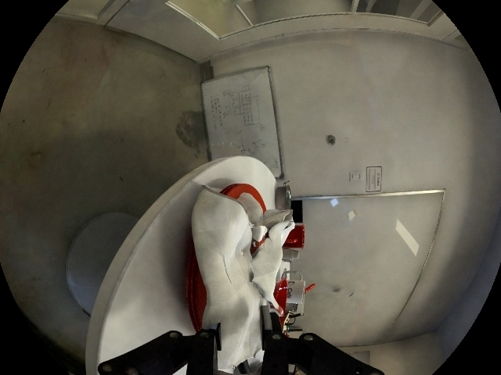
**Question:** How much approach distance remains between the fingertips and the red plate at x=195, y=316? Reply in plain English.
**Answer:** Something like 1.5 centimetres.

**Question:** What's the left-right, up-down, front-back correction to get the jaws on the metal container at x=281, y=197? Reply in plain English.
**Answer:** 9.9 centimetres to the right, 11.8 centimetres up and 40.5 centimetres forward in the gripper frame.

**Question:** Aligning with the red plate at x=195, y=316. Lateral correction? Vertical correction? Reply in plain English.
**Answer:** Translate 4.7 centimetres to the left and 1.8 centimetres down.

